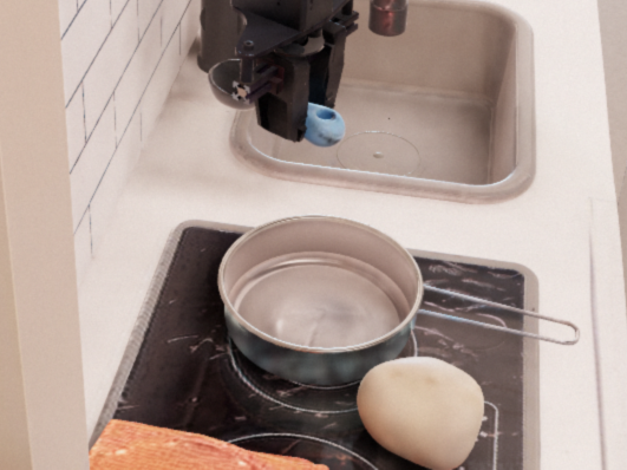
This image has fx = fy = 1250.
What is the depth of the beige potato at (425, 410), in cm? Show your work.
Real span ≈ 5.4 cm
Opposite edges: (362, 379), (476, 436)
Span in the image = √((476 − 362)² + (436 − 379)²) = 127 px
Depth = focal length × real span / span in the image = 1250 × 5.4 / 127 = 53.1 cm
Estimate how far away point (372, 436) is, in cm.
54.3
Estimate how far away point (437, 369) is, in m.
0.54
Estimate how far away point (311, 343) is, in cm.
60.4
